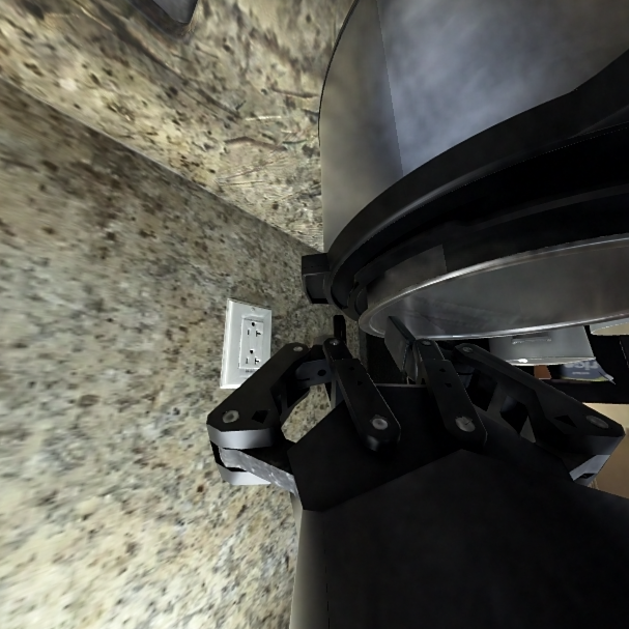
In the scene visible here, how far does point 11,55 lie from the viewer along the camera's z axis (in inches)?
7.94

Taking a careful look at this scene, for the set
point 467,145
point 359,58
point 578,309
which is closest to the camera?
point 467,145

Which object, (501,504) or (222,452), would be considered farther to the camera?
(222,452)

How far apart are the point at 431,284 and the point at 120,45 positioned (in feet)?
0.972

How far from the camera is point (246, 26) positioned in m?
0.180

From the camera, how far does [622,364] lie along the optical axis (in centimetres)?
77.5

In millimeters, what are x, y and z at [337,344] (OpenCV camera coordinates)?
(13, 16, 121)

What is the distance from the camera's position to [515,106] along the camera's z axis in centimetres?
7.1

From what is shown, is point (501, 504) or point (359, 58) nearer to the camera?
point (501, 504)

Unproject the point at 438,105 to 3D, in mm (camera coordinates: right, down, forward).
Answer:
(47, -77, 87)

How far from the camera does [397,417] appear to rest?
8.0 cm

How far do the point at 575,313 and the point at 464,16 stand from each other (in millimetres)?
220

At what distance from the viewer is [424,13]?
100 mm

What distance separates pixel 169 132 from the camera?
258mm

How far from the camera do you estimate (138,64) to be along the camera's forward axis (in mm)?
204

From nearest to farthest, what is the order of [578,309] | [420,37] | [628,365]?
[420,37] < [578,309] < [628,365]

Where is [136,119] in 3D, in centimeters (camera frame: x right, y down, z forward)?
(-17.7, -19.5, 24.7)

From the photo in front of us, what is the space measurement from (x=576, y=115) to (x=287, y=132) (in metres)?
0.257

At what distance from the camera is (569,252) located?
0.079 metres

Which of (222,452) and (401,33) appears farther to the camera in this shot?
(401,33)

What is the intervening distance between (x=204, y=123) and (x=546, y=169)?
0.294m

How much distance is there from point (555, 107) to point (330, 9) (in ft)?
0.651
